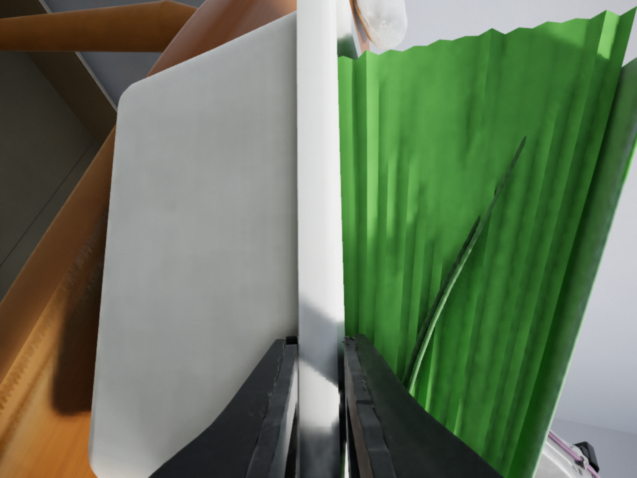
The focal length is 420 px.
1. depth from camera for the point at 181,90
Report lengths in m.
0.13 m
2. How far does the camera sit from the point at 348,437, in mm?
86 mm
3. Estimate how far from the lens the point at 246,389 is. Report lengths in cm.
7 cm
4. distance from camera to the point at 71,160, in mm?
1009 mm
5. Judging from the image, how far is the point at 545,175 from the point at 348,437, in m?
0.09 m
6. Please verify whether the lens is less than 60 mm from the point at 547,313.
No
